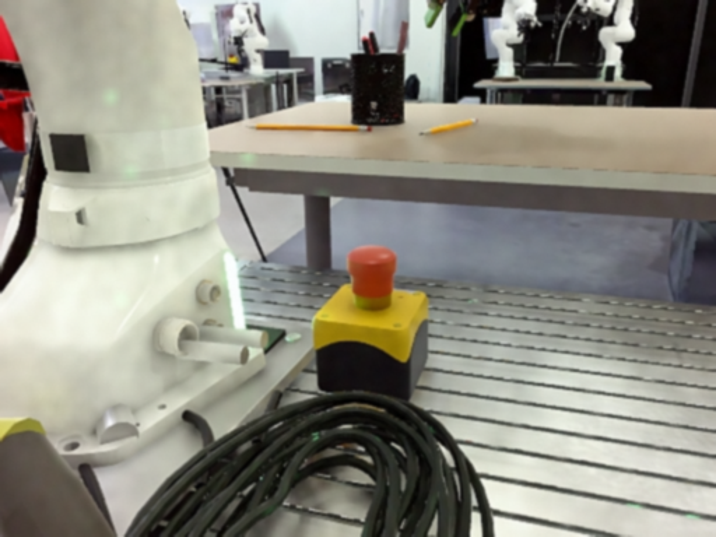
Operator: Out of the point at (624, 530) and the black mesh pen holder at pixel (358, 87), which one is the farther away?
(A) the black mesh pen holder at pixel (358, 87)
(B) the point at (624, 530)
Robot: A
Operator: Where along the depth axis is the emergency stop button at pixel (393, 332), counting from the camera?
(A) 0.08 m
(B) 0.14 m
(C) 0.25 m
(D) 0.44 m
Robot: D
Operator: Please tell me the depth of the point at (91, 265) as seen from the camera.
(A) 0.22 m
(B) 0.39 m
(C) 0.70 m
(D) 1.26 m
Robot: B
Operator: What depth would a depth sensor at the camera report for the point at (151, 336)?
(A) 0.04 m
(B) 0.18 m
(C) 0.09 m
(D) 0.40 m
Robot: D
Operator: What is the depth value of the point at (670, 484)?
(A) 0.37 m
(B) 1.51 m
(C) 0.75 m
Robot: A
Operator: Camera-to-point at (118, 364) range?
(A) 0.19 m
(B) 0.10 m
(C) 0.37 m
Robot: C
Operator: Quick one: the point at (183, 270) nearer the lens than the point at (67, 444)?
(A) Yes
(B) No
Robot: B
